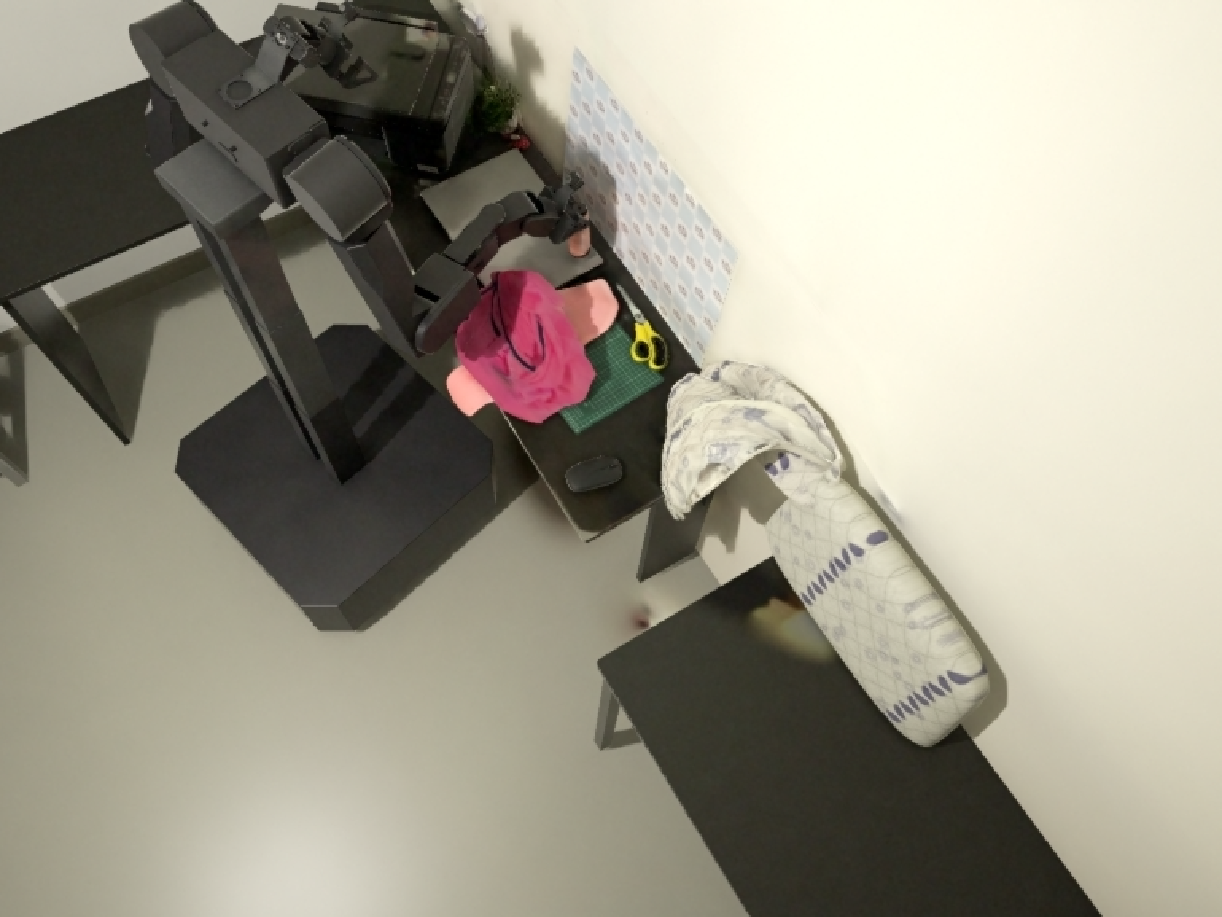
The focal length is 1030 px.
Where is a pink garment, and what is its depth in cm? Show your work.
Position in the image: (522, 362)
Endpoints: (481, 385), (564, 312)
Apparent size = sqrt((564 - 481)^2 + (385 - 312)^2) = 111 px
Actual size ≈ 22.0 cm
Distance = focal length * actual size / apparent size = 1030 * 22.0 / 111 = 204.1 cm
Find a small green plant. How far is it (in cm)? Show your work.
Position in the image: (503, 112)
Endpoints: (469, 111), (515, 103)
Apparent size = sqrt((515 - 469)^2 + (111 - 103)^2) = 47 px
Actual size ≈ 10.4 cm
Distance = focal length * actual size / apparent size = 1030 * 10.4 / 47 = 227.9 cm
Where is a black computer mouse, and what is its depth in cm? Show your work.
Position in the image: (584, 473)
Endpoints: (566, 481), (620, 466)
Apparent size = sqrt((620 - 566)^2 + (481 - 466)^2) = 56 px
Actual size ≈ 10.9 cm
Distance = focal length * actual size / apparent size = 1030 * 10.9 / 56 = 200.5 cm
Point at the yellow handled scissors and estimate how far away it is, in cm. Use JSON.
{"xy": [642, 331], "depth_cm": 214.3}
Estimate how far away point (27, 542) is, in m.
2.678
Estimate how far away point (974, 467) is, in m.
1.487
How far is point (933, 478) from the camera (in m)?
1.591
